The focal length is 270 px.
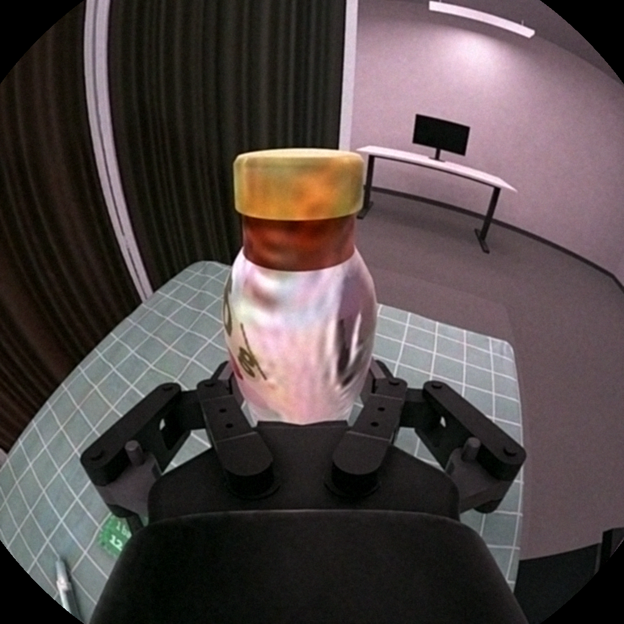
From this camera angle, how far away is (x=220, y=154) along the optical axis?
0.524 metres

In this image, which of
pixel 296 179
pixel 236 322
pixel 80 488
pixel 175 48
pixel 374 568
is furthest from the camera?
pixel 175 48

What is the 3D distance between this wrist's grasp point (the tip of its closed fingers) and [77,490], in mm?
294

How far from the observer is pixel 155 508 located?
4.3 centimetres

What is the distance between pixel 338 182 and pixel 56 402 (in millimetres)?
428

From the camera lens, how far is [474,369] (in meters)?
0.311

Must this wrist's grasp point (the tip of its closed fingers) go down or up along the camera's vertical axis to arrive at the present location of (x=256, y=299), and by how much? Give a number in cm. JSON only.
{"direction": "up", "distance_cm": 3.7}

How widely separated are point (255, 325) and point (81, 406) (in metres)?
0.342

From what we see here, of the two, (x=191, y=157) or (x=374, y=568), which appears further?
(x=191, y=157)

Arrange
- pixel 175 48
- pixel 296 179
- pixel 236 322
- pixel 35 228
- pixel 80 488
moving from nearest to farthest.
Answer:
1. pixel 296 179
2. pixel 236 322
3. pixel 80 488
4. pixel 35 228
5. pixel 175 48

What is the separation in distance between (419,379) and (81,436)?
0.424 metres

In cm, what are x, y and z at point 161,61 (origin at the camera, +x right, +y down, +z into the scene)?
(-32.8, -54.4, 32.6)

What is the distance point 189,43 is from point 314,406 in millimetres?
705

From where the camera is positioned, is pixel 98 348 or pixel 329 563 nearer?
pixel 329 563

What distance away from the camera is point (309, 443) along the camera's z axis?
0.074 m

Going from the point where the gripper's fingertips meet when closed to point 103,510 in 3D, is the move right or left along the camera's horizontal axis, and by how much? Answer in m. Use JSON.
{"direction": "left", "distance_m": 0.203}

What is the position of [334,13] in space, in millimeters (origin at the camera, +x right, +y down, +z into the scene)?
(52, -694, 333)

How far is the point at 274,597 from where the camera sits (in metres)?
0.014

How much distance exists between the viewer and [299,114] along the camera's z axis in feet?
1.665

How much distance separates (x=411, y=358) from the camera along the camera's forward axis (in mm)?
327

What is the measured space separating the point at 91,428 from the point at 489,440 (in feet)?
1.212

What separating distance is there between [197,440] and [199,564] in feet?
0.866

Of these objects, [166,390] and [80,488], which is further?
[80,488]

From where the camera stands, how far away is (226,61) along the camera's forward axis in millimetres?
376

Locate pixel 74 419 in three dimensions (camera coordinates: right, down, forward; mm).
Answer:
(-301, 136, 221)

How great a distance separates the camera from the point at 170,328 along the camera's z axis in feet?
1.157

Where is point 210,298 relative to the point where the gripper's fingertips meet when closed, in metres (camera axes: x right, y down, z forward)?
(-0.157, -0.054, 0.255)
